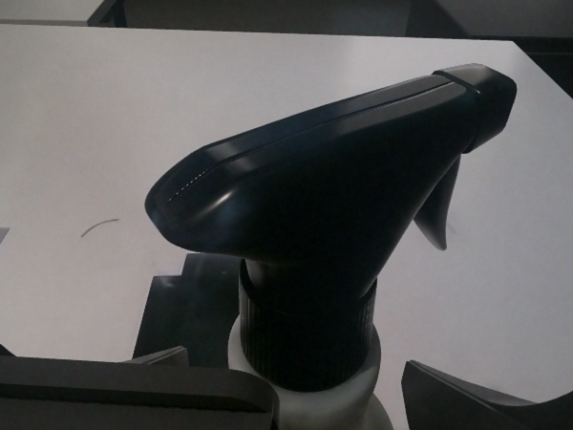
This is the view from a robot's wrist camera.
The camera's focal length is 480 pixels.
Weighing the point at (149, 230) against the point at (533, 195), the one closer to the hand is the point at (149, 230).
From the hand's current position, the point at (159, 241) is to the left.
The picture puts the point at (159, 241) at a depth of 42.2 cm.
